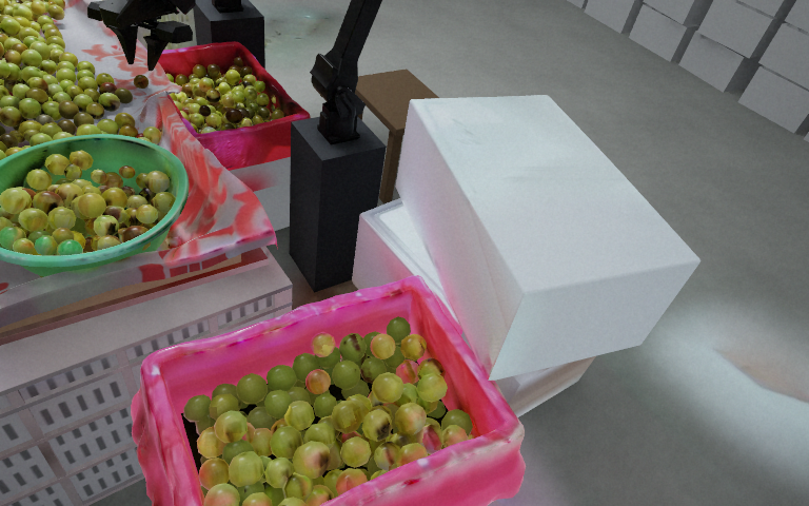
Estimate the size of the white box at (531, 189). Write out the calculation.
True span ≈ 44.3 cm
Opposite edges: (487, 96), (608, 353)
Span in the image = √((608 - 487)² + (353 - 96)²) = 284 px
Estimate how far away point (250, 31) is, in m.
1.47
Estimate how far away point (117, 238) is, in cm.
73.1
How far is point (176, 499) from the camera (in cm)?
59.6
